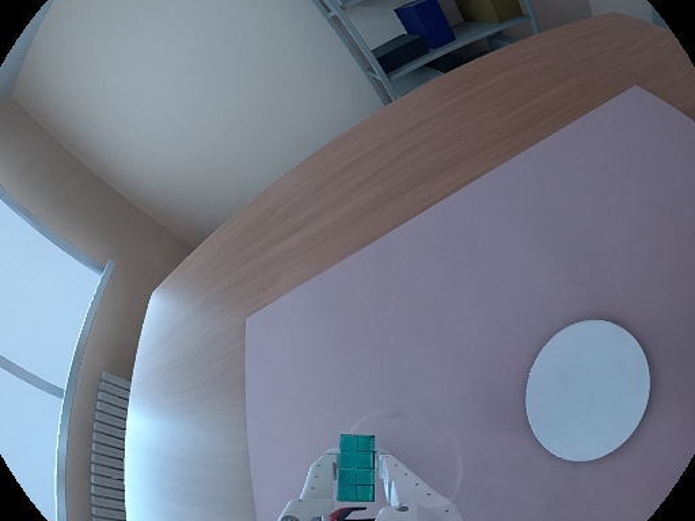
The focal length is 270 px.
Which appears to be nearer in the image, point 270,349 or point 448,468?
point 448,468

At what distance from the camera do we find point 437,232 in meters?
0.24

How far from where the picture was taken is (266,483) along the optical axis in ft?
0.61

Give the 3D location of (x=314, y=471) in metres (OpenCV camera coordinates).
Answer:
(-0.017, 0.105, 0.108)

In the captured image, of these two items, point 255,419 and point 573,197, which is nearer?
point 573,197

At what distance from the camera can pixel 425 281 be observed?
21.8 centimetres

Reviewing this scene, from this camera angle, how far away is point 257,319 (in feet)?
1.02

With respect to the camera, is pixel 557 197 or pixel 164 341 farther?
pixel 164 341

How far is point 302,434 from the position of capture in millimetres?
200

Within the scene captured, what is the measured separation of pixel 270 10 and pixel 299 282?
5.260ft

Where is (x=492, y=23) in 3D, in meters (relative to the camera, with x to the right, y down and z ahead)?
(0.785, -1.286, 0.941)

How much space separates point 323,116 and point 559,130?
1.61 metres

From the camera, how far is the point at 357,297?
0.25 meters

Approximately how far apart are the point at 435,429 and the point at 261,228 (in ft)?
1.25

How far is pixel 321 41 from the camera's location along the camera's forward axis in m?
1.21

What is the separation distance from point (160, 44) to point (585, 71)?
1.88 meters

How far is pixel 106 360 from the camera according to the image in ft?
3.37
